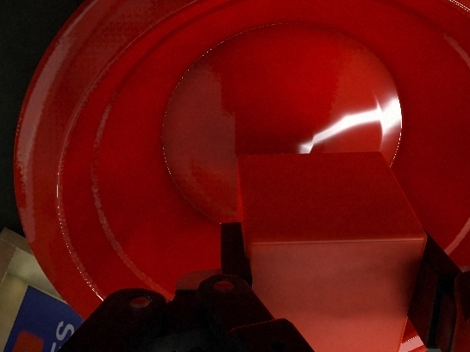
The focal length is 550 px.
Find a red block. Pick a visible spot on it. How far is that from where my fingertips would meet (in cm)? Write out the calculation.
Where the fingertips would meet: pixel (314, 246), depth ≈ 17.2 cm
Red block: pixel (347, 263), depth ≈ 14.3 cm
Forward = object depth - fingertip depth = 14.3 - 17.2 = -2.9 cm
Right of the fingertips ≈ 0.4 cm
Down from the fingertips ≈ 0.2 cm
Straight-line distance = √(forward² + right² + down²) = √((-2.9)² + 0.4² + 0.2²) = 2.9 cm
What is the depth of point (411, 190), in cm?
21.5
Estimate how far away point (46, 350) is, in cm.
22.6
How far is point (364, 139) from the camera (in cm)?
21.4
